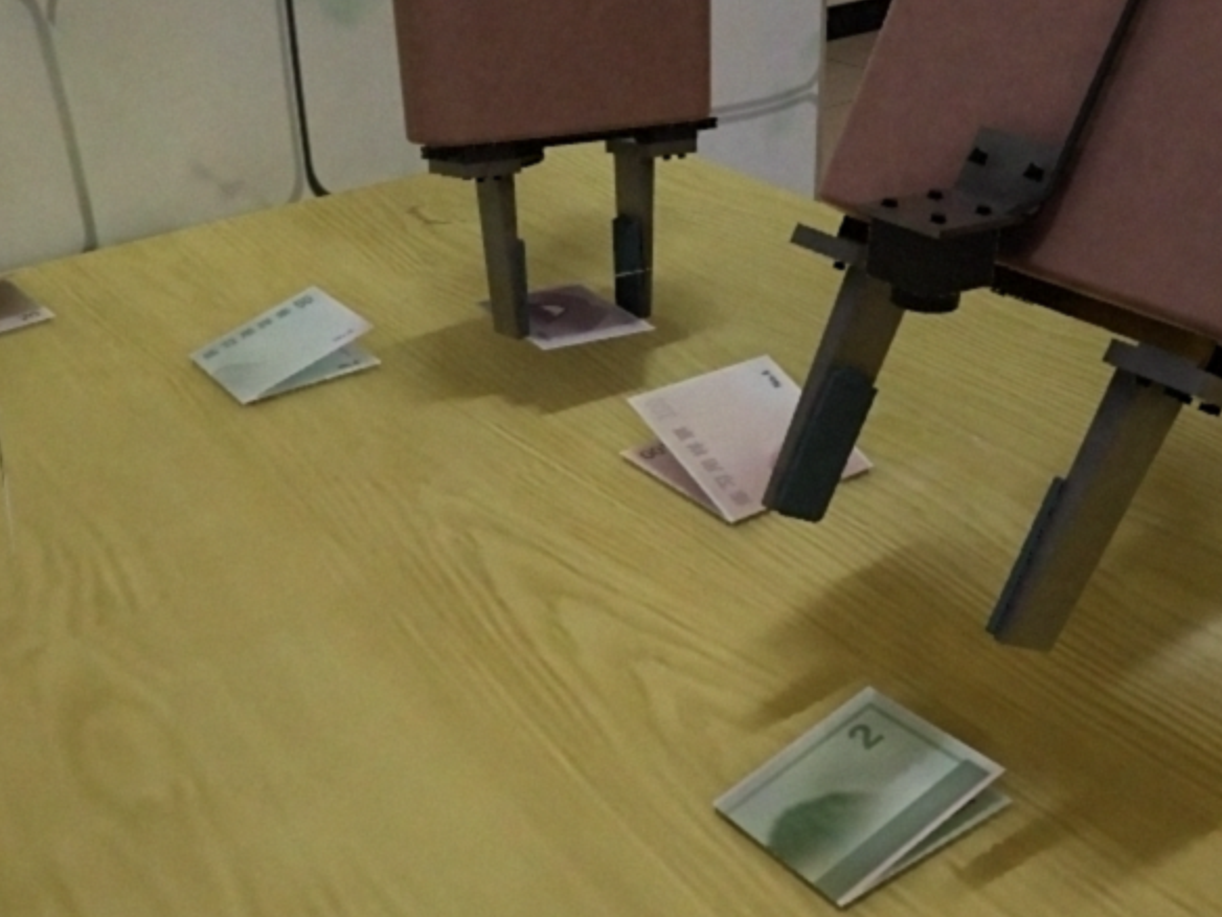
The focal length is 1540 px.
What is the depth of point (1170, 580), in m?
0.553
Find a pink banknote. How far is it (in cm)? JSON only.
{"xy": [695, 457], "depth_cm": 62.1}
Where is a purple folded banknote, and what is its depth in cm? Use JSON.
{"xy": [570, 321], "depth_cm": 70.3}
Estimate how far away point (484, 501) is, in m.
0.626
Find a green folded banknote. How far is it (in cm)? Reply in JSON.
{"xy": [844, 828], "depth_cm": 44.0}
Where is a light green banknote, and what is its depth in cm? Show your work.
Pixel: (258, 361)
Endpoints: (201, 367), (363, 320)
Size in the image = sqrt((363 - 201)**2 + (367 - 320)**2) = 169 px
True size ~ 8.3 cm
Depth = focal length * true size / size in the image = 1540 * 8.3 / 169 = 75.6 cm
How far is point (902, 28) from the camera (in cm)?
42.7
